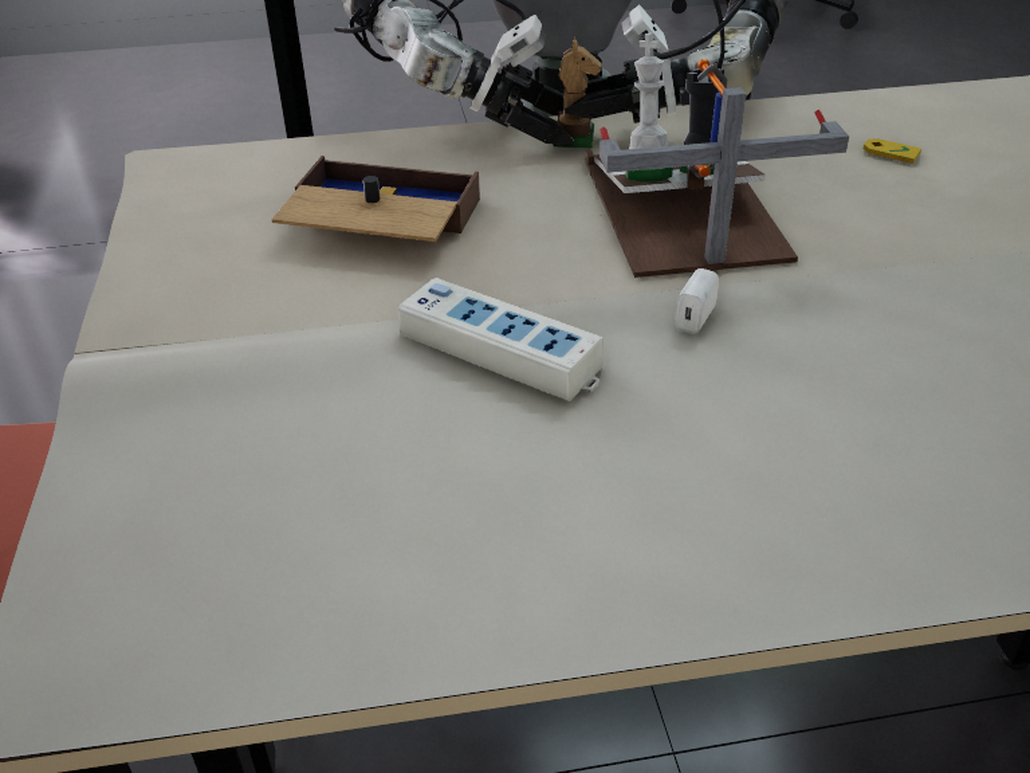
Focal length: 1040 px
How wide is the power strip, for grasping purposes?
About 2.5 inches across.
How far is the king at (648, 79) from me, looking through this camera?
Around 39.7 inches.
Out of the white charger and the tag, which is closer in?
The nearer one is the white charger.
